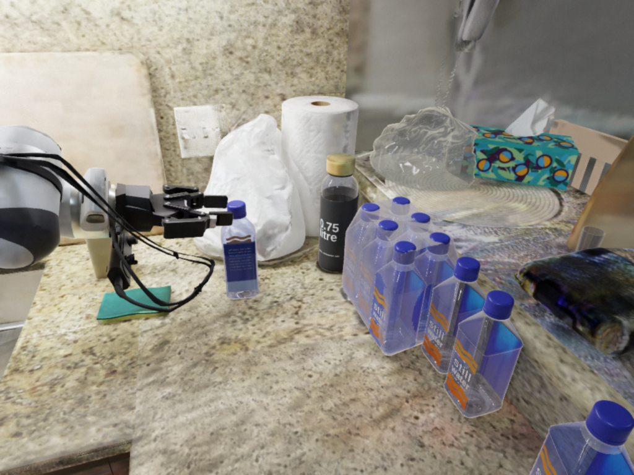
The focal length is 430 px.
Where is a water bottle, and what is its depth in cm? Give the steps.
Position in the image: (246, 269)
Endpoints: (222, 251), (256, 247)
Apparent span = sqrt((256 - 222)**2 + (251 - 247)**2) = 34 px
Actual span ~ 5.8 cm
Distance = focal length * actual span / apparent span = 430 * 5.8 / 34 = 73.4 cm
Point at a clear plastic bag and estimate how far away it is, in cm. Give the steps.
Position in the image: (444, 143)
Endpoints: (373, 144), (472, 150)
Apparent span = sqrt((472 - 373)**2 + (150 - 144)**2) = 99 px
Actual span ~ 22.9 cm
Distance = focal length * actual span / apparent span = 430 * 22.9 / 99 = 99.5 cm
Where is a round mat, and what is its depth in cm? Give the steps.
Position in the image: (501, 196)
Endpoints: (387, 188), (557, 213)
Apparent span = sqrt((557 - 387)**2 + (213 - 188)**2) = 172 px
Actual span ~ 33.2 cm
Distance = focal length * actual span / apparent span = 430 * 33.2 / 172 = 83.0 cm
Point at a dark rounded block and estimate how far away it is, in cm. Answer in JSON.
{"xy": [600, 283], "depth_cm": 55.8}
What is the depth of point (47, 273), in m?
0.842
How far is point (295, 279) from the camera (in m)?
0.846
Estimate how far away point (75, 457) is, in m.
0.520
